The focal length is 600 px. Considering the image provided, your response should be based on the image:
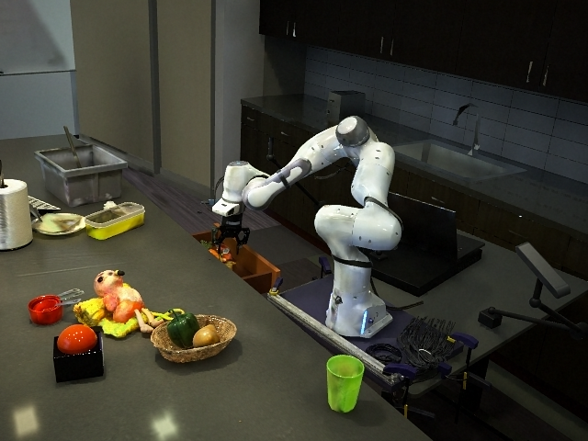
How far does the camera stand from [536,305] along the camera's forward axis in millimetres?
1393

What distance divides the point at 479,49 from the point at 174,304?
211.7 cm

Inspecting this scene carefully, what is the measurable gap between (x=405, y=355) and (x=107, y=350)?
837 millimetres

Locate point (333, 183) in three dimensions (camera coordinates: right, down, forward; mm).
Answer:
(266, -248, 3964)

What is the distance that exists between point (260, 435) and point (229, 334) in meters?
0.348

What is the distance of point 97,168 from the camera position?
245.8cm

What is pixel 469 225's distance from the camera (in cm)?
304.8

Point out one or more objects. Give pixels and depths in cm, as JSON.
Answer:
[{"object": "plate", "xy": [75, 226], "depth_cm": 227.8}, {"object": "black box", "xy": [73, 359], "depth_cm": 142.3}, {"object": "gray storage bin", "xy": [83, 181], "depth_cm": 245.3}, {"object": "light green cup", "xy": [341, 401], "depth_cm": 137.2}, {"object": "pink plush toy", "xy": [129, 299], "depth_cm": 165.4}]

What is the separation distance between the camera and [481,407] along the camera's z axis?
9.328ft

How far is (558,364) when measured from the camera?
2.748m

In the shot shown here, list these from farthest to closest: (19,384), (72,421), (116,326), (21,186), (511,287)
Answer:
(511,287)
(21,186)
(116,326)
(19,384)
(72,421)

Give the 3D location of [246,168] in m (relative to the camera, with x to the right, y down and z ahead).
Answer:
(-0.163, -0.179, 2.049)

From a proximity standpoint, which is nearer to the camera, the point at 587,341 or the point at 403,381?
the point at 403,381

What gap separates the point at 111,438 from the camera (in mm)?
1275

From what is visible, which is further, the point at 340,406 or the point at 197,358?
the point at 197,358

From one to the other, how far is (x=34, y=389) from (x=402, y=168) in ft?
7.976

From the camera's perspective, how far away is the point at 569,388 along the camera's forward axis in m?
2.723

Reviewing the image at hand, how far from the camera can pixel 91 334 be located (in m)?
1.450
